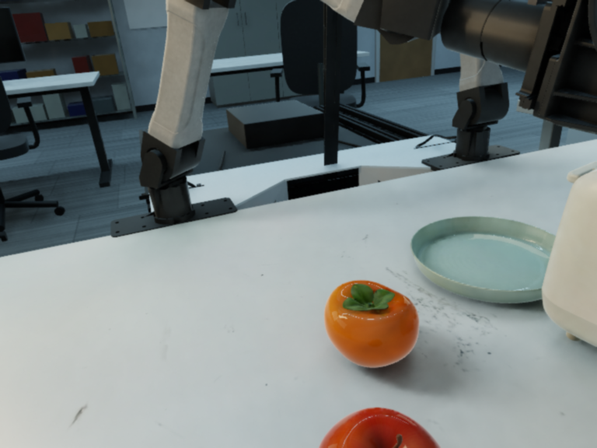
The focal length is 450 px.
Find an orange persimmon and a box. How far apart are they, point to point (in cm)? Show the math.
Orange persimmon: pixel (358, 306), depth: about 38.9 cm
Box: pixel (260, 124), depth: about 120.2 cm
Gap in the image plane: about 37.1 cm
Depth gap = 120.2 - 38.9 = 81.3 cm
Straight-line distance = sqrt(gap in the image plane^2 + depth gap^2) = sqrt(37.1^2 + 81.3^2) = 89.4 cm
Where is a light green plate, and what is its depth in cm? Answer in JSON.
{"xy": [501, 246], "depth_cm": 56.9}
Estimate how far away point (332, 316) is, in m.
0.389
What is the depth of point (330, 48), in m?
0.820
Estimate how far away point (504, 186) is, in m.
0.761
